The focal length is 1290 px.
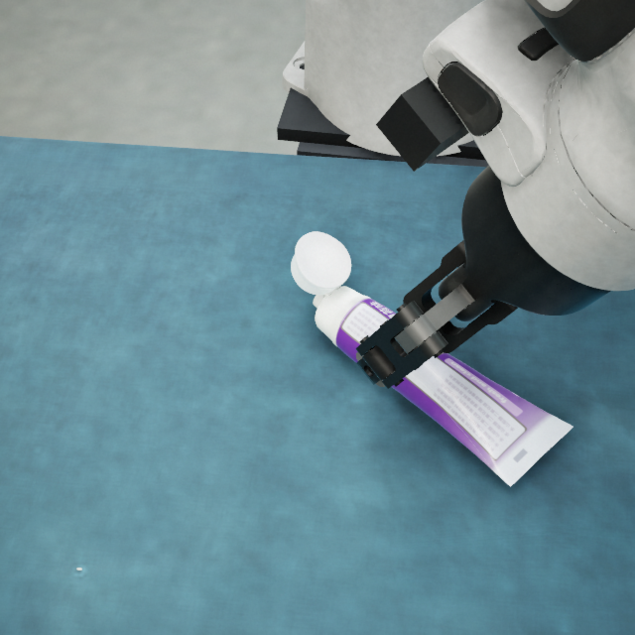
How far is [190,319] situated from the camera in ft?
2.462

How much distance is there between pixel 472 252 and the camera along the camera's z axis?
0.545 m

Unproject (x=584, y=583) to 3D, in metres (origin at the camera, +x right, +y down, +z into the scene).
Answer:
(0.129, 0.128, 0.621)

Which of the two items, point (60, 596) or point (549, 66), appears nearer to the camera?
point (549, 66)

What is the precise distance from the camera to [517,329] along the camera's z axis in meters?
0.740

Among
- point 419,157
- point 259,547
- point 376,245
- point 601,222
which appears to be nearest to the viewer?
point 601,222

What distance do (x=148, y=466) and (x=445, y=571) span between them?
0.165 metres

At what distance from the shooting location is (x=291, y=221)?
0.809 metres

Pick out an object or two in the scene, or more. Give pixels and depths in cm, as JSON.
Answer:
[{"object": "purple toothpaste tube", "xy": [500, 428], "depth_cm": 66.3}]

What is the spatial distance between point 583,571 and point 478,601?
0.055 m

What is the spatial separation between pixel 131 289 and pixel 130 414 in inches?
3.86

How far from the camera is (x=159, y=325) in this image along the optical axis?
0.748m

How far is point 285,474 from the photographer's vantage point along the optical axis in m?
0.670

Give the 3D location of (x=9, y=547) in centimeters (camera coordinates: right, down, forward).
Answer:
(-15.4, 11.5, 64.2)

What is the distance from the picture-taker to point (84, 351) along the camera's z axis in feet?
2.410

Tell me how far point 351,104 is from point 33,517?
35.1 centimetres

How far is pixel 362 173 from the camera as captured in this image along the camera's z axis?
2.760ft

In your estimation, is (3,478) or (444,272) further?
(3,478)
